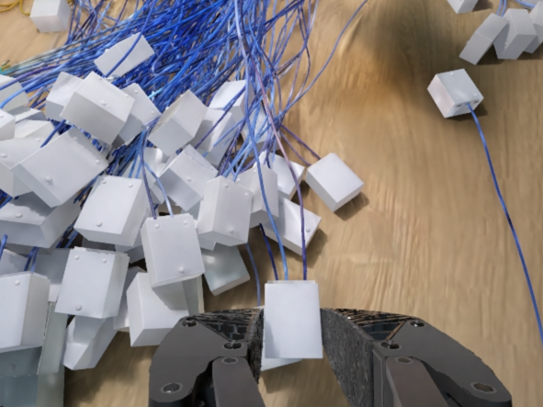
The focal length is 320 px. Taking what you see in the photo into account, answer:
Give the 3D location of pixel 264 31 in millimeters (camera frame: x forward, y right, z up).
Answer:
(268, -6, 143)

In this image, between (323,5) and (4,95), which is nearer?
(4,95)

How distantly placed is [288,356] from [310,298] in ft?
0.09

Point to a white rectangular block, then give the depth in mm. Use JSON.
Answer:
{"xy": [301, 312], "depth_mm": 142}

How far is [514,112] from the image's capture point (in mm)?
268

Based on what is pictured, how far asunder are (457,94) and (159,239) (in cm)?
24.5

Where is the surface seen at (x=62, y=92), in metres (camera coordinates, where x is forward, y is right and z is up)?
(0.214, -0.141, 0.075)

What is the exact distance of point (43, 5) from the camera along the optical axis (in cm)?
29.7

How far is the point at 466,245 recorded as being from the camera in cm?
21.9

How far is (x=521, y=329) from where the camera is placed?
197mm

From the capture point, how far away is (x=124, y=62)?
211 millimetres

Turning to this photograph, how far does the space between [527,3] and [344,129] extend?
0.24 metres

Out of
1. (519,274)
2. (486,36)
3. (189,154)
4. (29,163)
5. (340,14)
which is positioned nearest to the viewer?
(29,163)

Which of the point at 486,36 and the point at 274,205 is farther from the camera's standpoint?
the point at 486,36

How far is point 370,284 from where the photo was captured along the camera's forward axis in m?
0.21

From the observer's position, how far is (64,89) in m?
0.22

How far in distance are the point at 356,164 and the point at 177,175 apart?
0.14m

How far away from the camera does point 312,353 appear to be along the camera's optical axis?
0.14 meters
